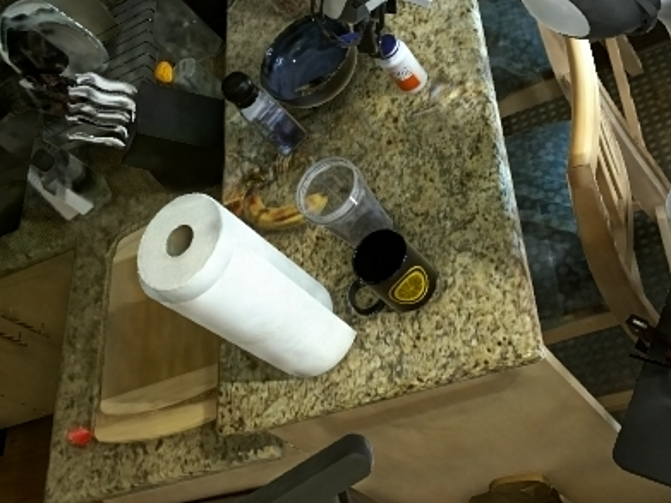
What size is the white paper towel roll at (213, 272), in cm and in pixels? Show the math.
True size: about 33.0 cm
Edges: (149, 221), (332, 367)
Size in the image = sqrt((332 - 149)^2 + (367 - 221)^2) = 234 px
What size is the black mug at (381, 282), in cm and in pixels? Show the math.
True size: about 12.1 cm
Edges: (354, 310), (416, 248)
Size in the image = sqrt((416 - 354)^2 + (310 - 248)^2) = 88 px
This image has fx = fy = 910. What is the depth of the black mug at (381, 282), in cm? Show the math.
Distance from the camera = focal length * true size / size in the image = 910 * 12.1 / 88 = 125.1 cm
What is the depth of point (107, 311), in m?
1.795
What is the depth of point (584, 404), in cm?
137.1
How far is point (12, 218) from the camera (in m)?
2.415
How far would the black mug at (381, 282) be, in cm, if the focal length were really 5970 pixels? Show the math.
Distance from the camera = focal length * true size / size in the image = 5970 * 12.1 / 88 = 820.9 cm
